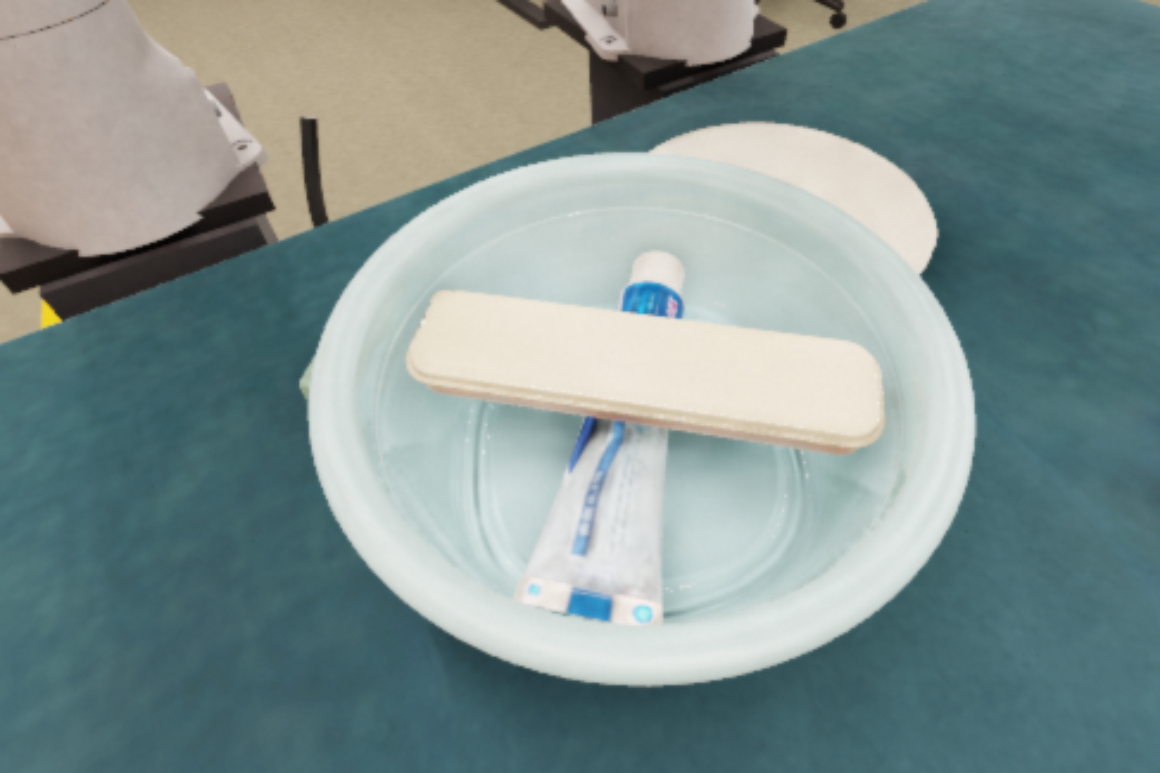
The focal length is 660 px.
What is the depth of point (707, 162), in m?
0.35
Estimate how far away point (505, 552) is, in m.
0.30
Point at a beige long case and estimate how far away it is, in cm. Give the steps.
Pixel: (526, 346)
Opposite edges: (413, 336), (883, 403)
Size in pixels = sqrt((883 - 413)^2 + (403 - 336)^2) = 475 px
True size: about 20.1 cm
Distance from the camera = focal length * true size / size in pixels = 660 * 20.1 / 475 = 27.9 cm
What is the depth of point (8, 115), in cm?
38.8
